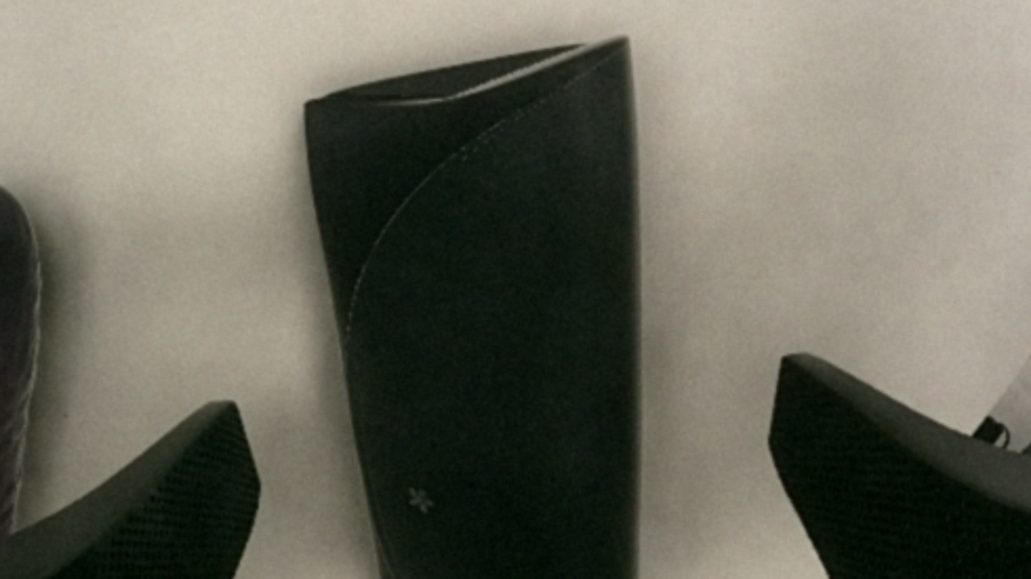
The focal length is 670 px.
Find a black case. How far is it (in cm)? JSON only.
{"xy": [484, 527], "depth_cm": 13.2}
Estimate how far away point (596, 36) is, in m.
0.148
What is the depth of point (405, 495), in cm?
13.7
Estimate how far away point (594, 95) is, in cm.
11.1
